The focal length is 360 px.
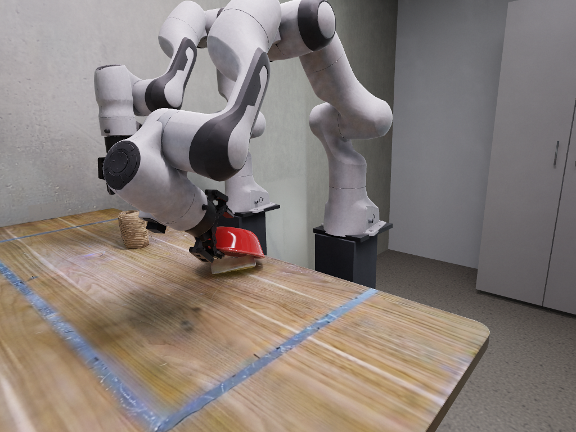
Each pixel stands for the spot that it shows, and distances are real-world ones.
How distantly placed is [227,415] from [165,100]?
78.1cm

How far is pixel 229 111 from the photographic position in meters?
0.548

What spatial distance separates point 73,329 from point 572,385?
2092mm

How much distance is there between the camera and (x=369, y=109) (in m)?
0.936

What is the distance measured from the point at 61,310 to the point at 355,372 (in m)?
0.543

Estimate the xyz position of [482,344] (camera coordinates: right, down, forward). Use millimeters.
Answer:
(290, 191, 533)

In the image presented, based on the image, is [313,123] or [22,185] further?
[22,185]

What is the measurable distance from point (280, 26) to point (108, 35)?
105.7 cm

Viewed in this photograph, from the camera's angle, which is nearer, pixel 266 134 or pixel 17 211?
pixel 17 211

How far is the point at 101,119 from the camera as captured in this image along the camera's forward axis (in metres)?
0.916

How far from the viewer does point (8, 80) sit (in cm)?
123.6

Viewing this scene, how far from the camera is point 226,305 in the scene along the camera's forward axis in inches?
26.21

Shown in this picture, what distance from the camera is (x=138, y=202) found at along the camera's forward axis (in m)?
0.532

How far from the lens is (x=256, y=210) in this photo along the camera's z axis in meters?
1.384

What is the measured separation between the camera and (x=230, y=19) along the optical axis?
0.634 metres

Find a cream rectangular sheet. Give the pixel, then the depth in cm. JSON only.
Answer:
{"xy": [219, 265], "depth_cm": 83.5}

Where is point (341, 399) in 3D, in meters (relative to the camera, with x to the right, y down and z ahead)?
(0.064, 0.220, 0.429)
